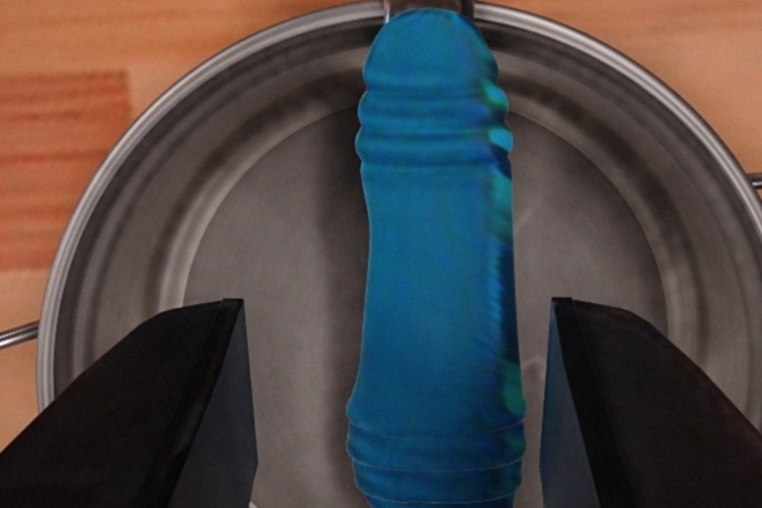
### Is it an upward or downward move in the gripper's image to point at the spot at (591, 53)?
That's a move up.

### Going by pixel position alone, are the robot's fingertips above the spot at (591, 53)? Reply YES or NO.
NO.

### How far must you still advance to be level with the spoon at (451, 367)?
11 millimetres from the fingertips.

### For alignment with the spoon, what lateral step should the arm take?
6 millimetres to the right to line up with the spoon.

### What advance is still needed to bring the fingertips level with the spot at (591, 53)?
I'd say 22 millimetres.

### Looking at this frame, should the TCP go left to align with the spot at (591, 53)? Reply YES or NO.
NO.

